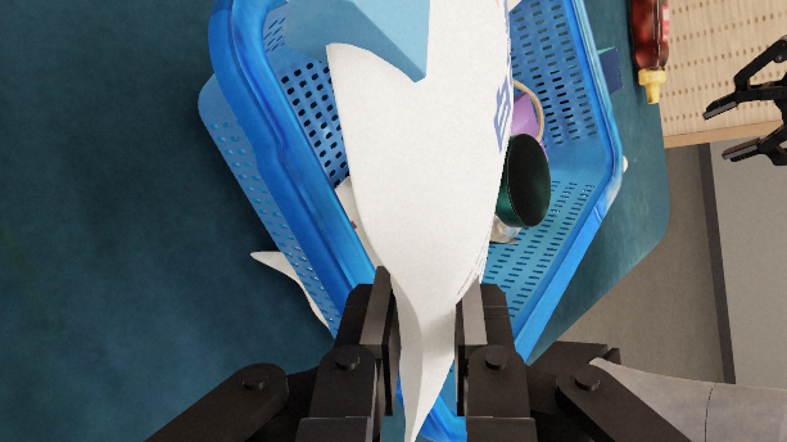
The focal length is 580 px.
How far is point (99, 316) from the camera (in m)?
0.274
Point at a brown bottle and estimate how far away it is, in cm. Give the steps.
Location: (645, 8)
Edges: (630, 26), (670, 24)
Size in pixels = √((670 − 630)² + (26 − 24)²) = 40 px
Real size ≈ 5.8 cm
Depth = focal length × real size ÷ size in pixels = 580 × 5.8 ÷ 40 = 84.1 cm
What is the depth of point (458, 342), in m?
0.131
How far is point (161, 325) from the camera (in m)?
0.297
